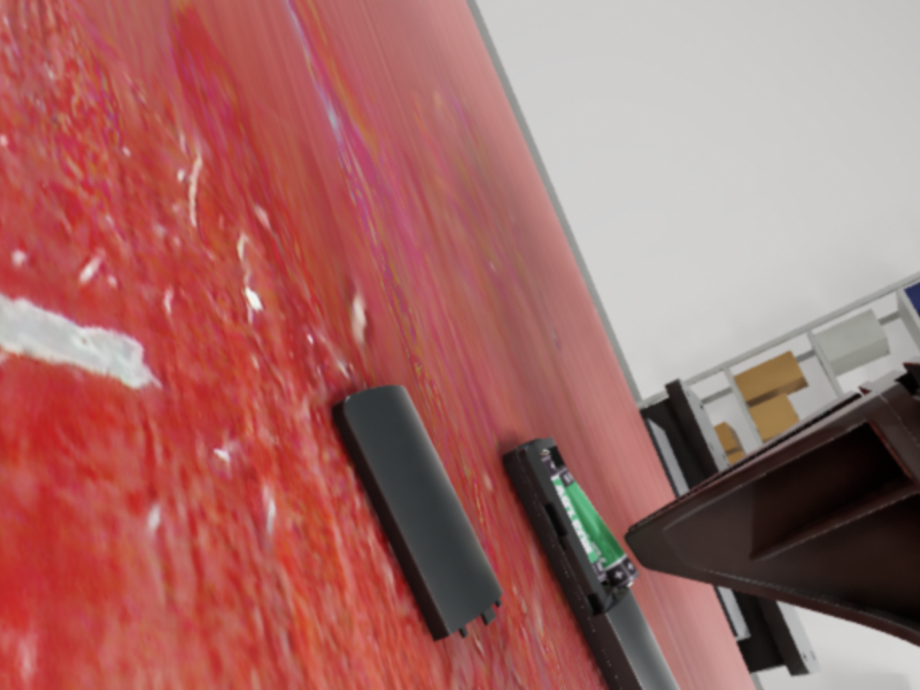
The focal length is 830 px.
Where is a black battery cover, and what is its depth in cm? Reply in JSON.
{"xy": [421, 532], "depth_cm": 18.1}
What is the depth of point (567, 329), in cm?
42.6
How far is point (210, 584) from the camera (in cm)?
12.9
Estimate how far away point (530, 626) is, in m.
0.226
